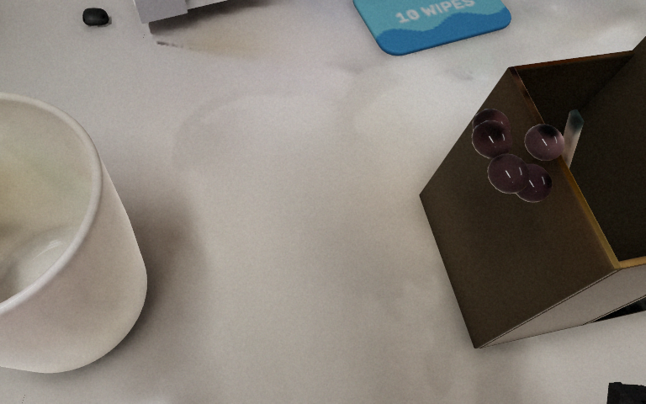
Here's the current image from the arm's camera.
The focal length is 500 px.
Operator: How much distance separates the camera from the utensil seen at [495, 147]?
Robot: Close to 0.146 m.
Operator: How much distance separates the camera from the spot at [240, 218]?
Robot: Close to 0.252 m.
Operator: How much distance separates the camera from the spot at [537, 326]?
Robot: Close to 0.207 m.
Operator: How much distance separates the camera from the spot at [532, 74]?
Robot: Close to 0.190 m.
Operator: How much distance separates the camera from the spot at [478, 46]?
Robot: Close to 0.320 m.
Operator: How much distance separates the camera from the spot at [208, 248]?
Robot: Close to 0.243 m.
